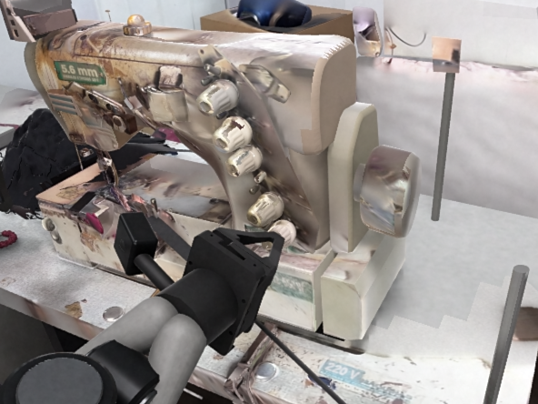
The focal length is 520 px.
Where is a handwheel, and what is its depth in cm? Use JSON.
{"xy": [375, 186], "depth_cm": 51.7}
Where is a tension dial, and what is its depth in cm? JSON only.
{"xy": [236, 137], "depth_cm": 48.9}
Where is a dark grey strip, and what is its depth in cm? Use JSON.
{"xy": [310, 371], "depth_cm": 52.1}
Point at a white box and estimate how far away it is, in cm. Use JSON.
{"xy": [506, 23], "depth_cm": 94.6}
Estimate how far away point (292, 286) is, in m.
0.611
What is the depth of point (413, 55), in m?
1.036
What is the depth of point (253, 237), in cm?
48.4
